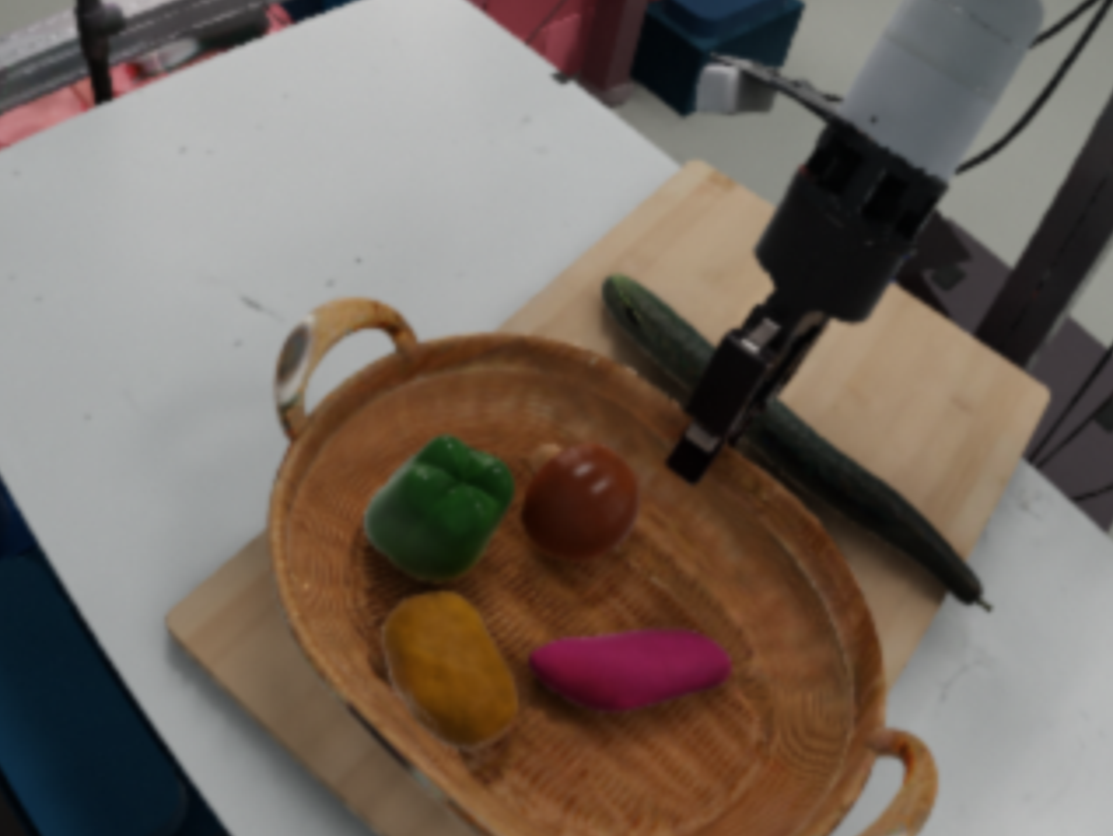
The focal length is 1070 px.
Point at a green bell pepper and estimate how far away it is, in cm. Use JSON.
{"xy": [425, 505], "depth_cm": 54.9}
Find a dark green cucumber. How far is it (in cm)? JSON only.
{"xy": [813, 473], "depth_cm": 66.0}
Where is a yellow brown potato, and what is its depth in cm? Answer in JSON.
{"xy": [474, 687], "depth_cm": 51.3}
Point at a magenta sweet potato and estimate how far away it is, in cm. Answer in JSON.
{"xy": [631, 673], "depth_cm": 54.1}
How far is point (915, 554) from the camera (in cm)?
63.6
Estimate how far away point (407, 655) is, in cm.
52.3
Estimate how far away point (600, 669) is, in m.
0.542
